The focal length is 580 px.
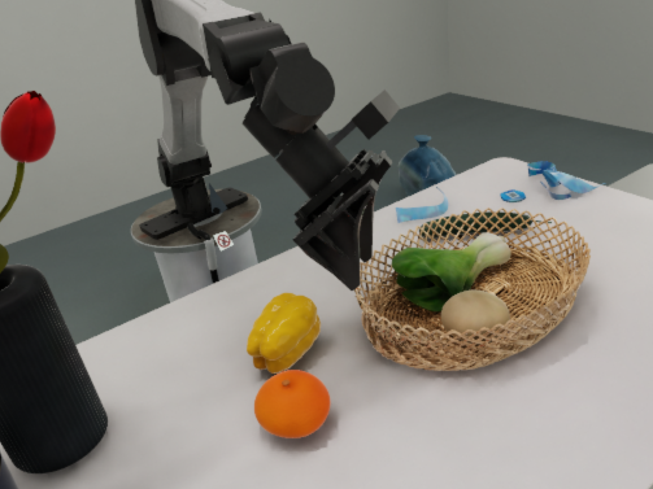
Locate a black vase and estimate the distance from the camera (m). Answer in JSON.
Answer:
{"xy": [46, 427], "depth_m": 0.560}

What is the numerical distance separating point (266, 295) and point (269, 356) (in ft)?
0.622

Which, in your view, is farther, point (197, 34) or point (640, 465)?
point (197, 34)

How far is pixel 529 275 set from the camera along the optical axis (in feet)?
2.518

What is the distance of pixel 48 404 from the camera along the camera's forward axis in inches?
21.79

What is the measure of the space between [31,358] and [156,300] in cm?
179.0

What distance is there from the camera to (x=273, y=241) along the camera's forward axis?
257.2cm

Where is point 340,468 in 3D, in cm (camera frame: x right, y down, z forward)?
(1.4, 21.1, 54.0)

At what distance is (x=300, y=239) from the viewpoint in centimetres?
58.6

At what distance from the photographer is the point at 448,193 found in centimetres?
103.1

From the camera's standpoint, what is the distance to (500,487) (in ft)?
1.634

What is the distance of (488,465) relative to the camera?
1.705ft

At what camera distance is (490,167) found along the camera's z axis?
3.633ft

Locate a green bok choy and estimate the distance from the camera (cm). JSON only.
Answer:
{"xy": [426, 273], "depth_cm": 70.7}

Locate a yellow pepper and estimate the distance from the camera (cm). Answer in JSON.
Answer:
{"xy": [296, 317], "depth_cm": 66.0}

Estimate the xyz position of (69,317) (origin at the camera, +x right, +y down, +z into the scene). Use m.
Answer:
(-0.970, 0.277, 2.250)

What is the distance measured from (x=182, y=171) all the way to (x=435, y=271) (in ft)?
1.694

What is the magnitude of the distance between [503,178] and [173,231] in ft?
1.985

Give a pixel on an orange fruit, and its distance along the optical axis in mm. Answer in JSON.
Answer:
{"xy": [277, 407], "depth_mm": 557}

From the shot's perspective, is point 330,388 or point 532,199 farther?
point 532,199

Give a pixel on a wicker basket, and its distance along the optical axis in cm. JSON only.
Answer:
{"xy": [518, 284], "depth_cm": 74.4}

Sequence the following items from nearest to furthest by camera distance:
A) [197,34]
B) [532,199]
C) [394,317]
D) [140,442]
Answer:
[140,442], [197,34], [394,317], [532,199]
